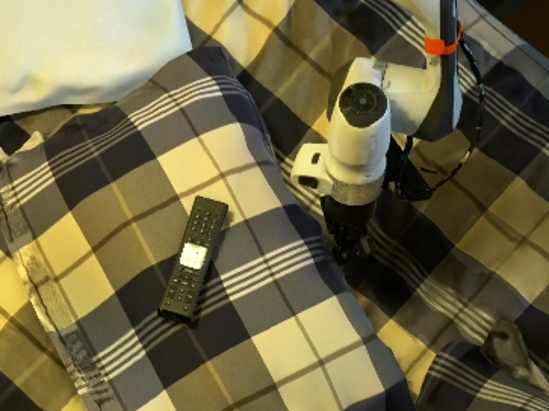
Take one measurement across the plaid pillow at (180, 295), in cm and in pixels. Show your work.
Real size ≈ 43.2 cm
Edge pixels: (61, 359), (319, 223)
Apparent size = √((319 - 61)² + (359 - 223)²) = 292 px
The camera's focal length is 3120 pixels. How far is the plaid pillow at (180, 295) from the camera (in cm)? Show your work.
Distance from the camera = focal length · real size / apparent size = 3120 · 43.2 / 292 = 461.6 cm
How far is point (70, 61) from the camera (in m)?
4.739
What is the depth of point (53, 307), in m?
4.595
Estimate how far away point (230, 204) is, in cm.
455.0
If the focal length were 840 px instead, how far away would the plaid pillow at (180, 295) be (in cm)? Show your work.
Distance from the camera = focal length · real size / apparent size = 840 · 43.2 / 292 = 124.3 cm
